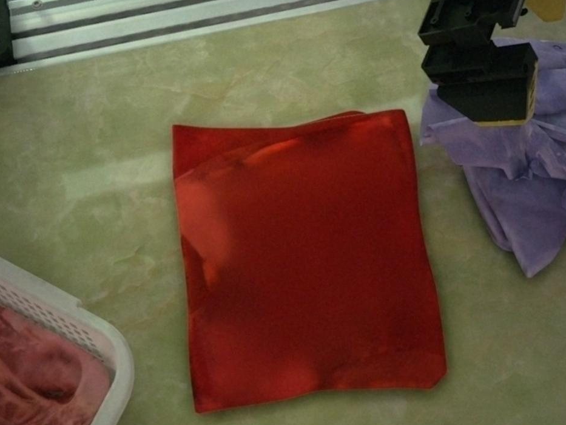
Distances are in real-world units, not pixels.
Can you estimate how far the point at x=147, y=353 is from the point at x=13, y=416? The distance is about 11.1 centimetres.
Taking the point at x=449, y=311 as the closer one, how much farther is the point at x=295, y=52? 8.1 centimetres, approximately.
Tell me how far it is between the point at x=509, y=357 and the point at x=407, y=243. My estimate is 13.1 centimetres.
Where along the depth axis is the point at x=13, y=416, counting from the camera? It's 42.8 centimetres away.
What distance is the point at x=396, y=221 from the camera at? Its depth is about 48.6 centimetres.
